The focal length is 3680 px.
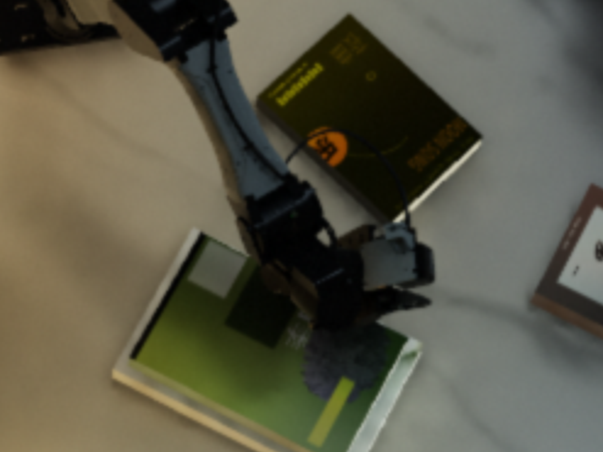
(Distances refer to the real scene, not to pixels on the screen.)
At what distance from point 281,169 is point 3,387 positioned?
44.2cm

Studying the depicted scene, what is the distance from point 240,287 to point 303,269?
22.1 cm

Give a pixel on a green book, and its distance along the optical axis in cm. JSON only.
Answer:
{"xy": [208, 345], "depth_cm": 404.7}

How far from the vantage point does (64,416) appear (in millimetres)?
4070

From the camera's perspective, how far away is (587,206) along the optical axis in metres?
4.166

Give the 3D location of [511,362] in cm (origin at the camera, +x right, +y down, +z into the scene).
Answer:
(23.6, 15.4, 413.0)

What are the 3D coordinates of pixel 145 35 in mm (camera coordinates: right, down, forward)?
(-161, -196, 3804)

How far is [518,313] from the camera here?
13.623 feet

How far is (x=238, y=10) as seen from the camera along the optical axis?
4263 mm

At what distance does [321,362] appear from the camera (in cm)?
404.9

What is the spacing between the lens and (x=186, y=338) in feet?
13.282

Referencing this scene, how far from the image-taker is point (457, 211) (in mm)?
4192

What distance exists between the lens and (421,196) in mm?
4169
